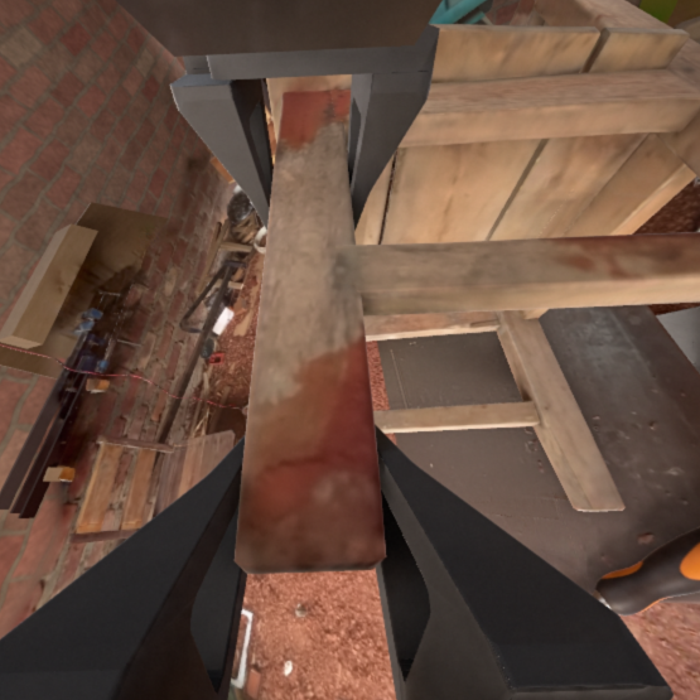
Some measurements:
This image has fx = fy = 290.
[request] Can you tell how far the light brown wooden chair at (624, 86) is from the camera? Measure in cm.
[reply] I'd say 18.0 centimetres.
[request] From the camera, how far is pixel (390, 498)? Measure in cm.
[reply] It's 7.5 centimetres away.
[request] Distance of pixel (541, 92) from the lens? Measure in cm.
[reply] It's roughly 17.5 centimetres from the lens.
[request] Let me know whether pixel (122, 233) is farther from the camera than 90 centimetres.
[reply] yes
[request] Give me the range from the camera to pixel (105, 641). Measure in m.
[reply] Depth: 0.036 metres.
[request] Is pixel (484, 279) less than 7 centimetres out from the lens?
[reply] no
